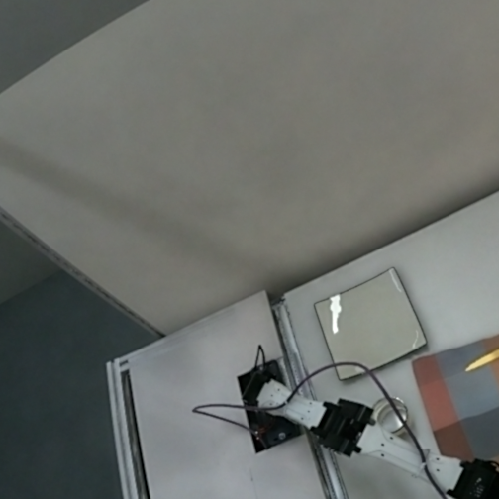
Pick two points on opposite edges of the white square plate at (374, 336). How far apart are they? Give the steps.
Actual size ≈ 21.7 cm
Opposite edges: (326, 345), (411, 305)
Size in the image = √((411 − 326)² + (345 − 305)²) = 94 px
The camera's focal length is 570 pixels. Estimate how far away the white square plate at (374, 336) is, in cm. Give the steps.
Distance from the camera = focal length × actual size / size in the image = 570 × 21.7 / 94 = 131.6 cm
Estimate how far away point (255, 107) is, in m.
1.020
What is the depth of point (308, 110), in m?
1.060
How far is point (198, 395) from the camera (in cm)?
136.6
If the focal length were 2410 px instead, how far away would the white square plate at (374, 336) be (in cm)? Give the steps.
Distance from the camera = focal length × actual size / size in the image = 2410 × 21.7 / 94 = 556.4 cm
